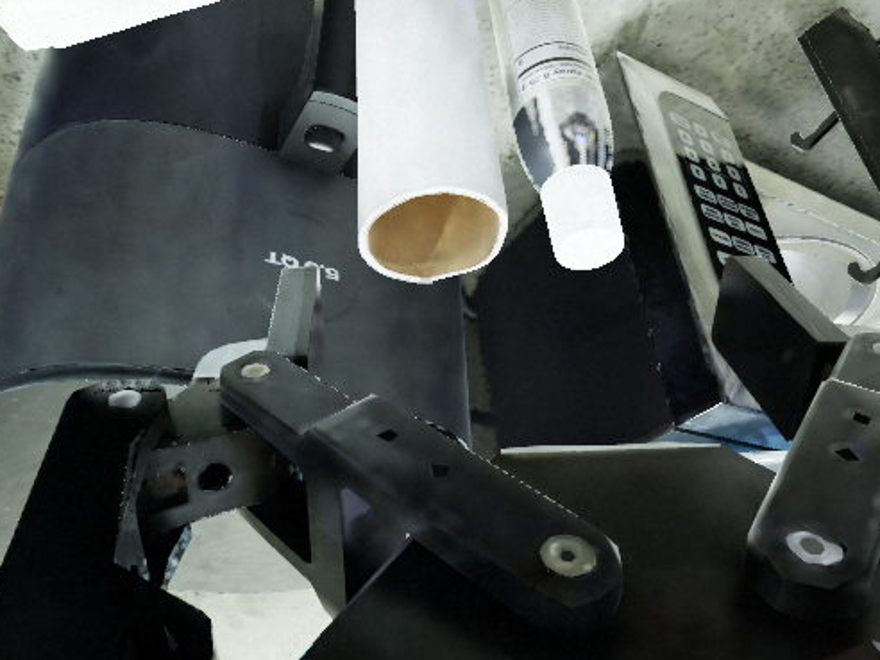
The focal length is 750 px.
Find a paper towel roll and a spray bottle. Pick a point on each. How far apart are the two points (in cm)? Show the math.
Paper towel roll: at (440, 158), depth ≈ 22.7 cm
Spray bottle: at (546, 59), depth ≈ 40.6 cm
Offset in the image plane ≈ 10.8 cm
Depth offset = 40.6 - 22.7 = 17.9 cm
Straight-line distance = sqrt(offset in the image plane^2 + depth offset^2) = sqrt(10.8^2 + 17.9^2) = 20.9 cm
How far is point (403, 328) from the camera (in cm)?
36.4
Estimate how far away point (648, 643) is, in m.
0.074
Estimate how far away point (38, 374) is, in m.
0.283
